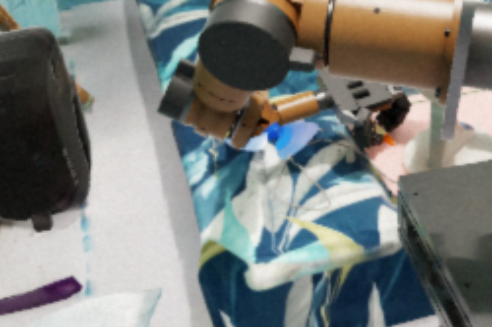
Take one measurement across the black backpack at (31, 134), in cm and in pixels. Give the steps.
Actual size ≈ 51.0 cm
Opposite edges: (9, 31), (51, 228)
Size in the image = √((51 - 9)² + (228 - 31)²) = 201 px
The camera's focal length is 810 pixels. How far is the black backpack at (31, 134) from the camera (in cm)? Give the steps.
Depth = focal length × actual size / size in the image = 810 × 51.0 / 201 = 205.5 cm
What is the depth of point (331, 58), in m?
1.018
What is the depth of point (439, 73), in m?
0.996
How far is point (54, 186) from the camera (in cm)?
196.0
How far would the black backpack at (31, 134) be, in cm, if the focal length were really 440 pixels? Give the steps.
Depth = focal length × actual size / size in the image = 440 × 51.0 / 201 = 111.6 cm
